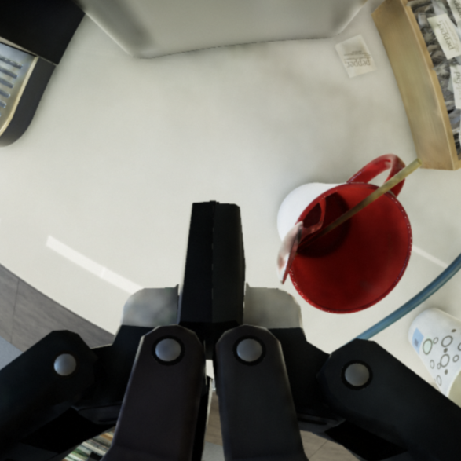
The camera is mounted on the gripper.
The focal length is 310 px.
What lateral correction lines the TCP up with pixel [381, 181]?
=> Close to 16.1 centimetres to the right.
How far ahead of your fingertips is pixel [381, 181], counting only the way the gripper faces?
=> About 17.2 centimetres.
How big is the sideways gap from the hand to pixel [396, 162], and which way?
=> From here, 12.6 centimetres to the right.
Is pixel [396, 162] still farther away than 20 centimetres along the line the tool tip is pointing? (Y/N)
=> N.
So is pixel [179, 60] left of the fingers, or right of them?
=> Left, that's it.
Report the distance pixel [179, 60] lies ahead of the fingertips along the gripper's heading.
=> 24.0 centimetres.
